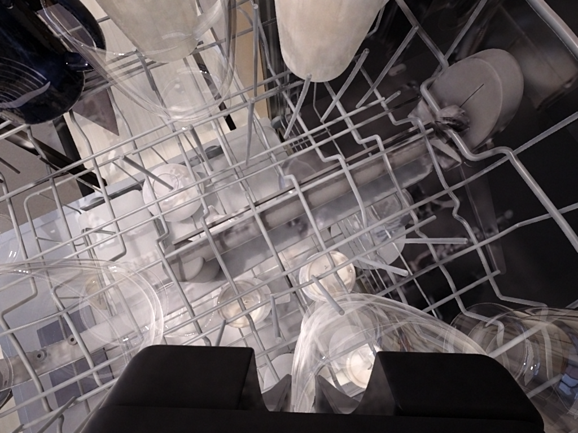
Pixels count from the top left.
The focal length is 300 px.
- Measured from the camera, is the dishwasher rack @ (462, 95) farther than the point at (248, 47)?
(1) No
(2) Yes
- (1) No
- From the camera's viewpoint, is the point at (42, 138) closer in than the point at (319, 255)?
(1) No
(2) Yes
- (1) No
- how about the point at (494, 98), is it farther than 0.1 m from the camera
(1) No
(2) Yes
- (2) Yes
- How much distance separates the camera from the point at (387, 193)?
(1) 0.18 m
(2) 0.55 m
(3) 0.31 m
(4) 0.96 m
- (3) 0.31 m
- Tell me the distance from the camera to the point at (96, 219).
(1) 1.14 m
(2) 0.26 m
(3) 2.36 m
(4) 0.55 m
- (4) 0.55 m
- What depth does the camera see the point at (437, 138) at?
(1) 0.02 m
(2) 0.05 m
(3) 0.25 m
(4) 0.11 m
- (3) 0.25 m
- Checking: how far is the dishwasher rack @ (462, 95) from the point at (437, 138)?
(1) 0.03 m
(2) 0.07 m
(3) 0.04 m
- (3) 0.04 m
